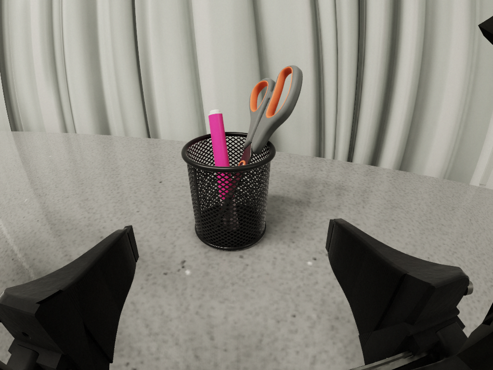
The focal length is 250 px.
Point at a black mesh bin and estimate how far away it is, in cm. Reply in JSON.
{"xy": [247, 234], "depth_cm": 25.8}
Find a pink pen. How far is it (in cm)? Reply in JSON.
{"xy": [214, 120], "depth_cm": 26.2}
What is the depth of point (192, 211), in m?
0.321
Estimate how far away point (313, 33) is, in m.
0.401
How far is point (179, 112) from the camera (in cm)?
52.5
